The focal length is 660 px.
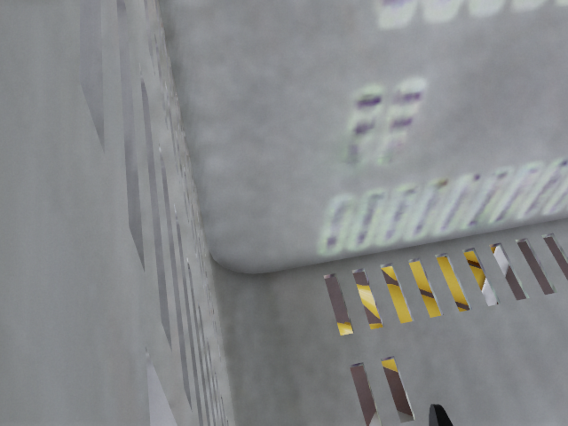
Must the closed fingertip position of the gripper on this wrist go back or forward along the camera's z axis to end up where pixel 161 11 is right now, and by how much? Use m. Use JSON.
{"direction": "forward", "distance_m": 0.172}

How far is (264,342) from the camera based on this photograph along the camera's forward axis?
421mm

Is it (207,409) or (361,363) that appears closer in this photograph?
(207,409)

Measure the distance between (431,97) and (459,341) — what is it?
160 mm

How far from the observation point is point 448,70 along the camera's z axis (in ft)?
1.153

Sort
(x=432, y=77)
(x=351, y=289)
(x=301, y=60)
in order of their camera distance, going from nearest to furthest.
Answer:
(x=301, y=60), (x=432, y=77), (x=351, y=289)

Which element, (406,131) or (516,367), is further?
(516,367)

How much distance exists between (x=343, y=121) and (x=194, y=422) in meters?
0.270

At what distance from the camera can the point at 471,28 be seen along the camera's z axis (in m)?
0.333

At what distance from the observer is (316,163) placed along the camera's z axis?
0.386 meters

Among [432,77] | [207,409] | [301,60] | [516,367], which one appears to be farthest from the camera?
[516,367]

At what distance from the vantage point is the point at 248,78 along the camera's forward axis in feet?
1.085

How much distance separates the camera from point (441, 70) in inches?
13.80

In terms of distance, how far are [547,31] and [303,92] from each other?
134 millimetres

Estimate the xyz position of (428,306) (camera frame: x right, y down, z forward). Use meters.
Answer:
(0.279, 0.181, 1.259)

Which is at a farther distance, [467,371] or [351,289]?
[351,289]

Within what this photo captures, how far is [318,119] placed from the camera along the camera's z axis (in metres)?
0.360

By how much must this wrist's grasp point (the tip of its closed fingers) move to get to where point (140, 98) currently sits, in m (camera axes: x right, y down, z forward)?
(-0.019, -0.053, -0.005)

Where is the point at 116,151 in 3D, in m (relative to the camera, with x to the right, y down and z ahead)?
(-0.019, -0.007, 0.075)

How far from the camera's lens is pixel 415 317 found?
16.99 inches

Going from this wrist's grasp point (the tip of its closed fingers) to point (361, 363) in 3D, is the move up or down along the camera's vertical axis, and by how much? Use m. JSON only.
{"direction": "down", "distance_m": 0.062}

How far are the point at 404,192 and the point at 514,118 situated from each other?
0.266 ft

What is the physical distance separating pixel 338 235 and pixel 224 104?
14.2cm

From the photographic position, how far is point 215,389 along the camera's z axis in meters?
0.203

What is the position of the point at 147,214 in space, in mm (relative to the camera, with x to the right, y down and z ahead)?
(-20, 0, 96)

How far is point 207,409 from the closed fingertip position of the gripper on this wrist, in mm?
37
